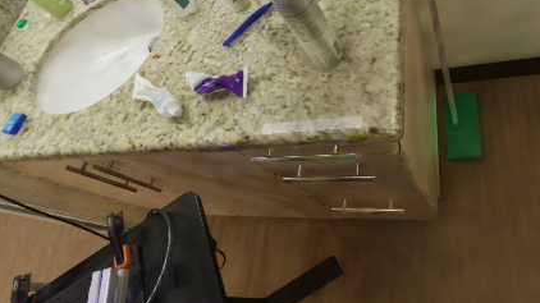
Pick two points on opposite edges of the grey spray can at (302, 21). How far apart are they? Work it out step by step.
Actual span: about 5.0 cm
Opposite edges: (290, 30), (321, 10)
Span in pixels = sqrt((321 - 290)^2 + (30 - 10)^2) = 37 px
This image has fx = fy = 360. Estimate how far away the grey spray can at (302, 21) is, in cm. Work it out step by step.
Distance = focal length * actual span / span in pixels = 360 * 5.0 / 37 = 48.6 cm
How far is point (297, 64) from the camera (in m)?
0.601
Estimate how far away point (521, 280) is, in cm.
104.1
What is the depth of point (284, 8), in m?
0.463
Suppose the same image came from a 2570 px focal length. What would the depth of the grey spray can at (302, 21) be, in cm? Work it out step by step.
Distance = focal length * actual span / span in pixels = 2570 * 5.0 / 37 = 347.3 cm
